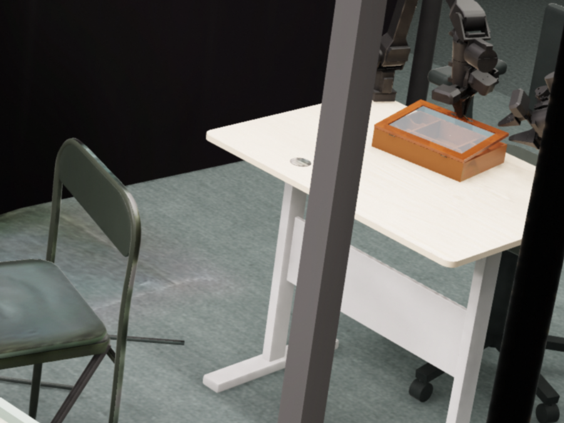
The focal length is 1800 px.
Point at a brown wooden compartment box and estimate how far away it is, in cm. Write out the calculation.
Location: (445, 151)
Endpoints: (386, 117), (500, 164)
Size in the image = sqrt((500 - 386)^2 + (164 - 117)^2) = 123 px
Actual size ≈ 29.8 cm
Distance from the camera = focal length * actual size / size in the image = 1800 * 29.8 / 123 = 436.1 cm
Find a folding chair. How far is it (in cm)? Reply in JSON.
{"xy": [51, 335], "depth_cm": 376.8}
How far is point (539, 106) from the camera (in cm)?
421.5
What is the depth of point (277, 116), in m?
4.456
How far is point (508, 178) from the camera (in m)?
4.282
